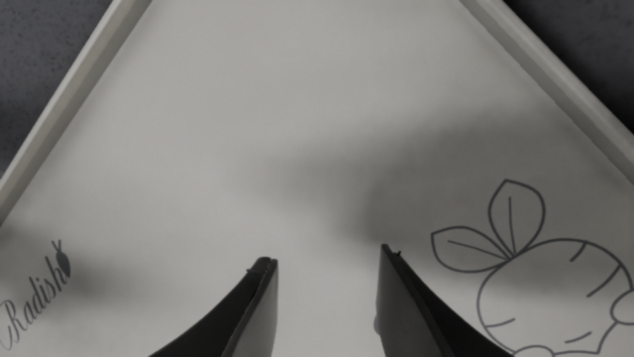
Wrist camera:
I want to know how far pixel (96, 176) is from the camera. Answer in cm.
20.0 centimetres.
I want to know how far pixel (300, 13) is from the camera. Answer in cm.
15.1 centimetres.
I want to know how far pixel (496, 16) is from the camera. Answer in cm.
12.1 centimetres.
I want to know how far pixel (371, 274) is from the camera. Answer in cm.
16.2 centimetres.
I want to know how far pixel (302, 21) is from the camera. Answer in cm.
15.1 centimetres.
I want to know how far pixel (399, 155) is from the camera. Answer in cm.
14.9 centimetres.
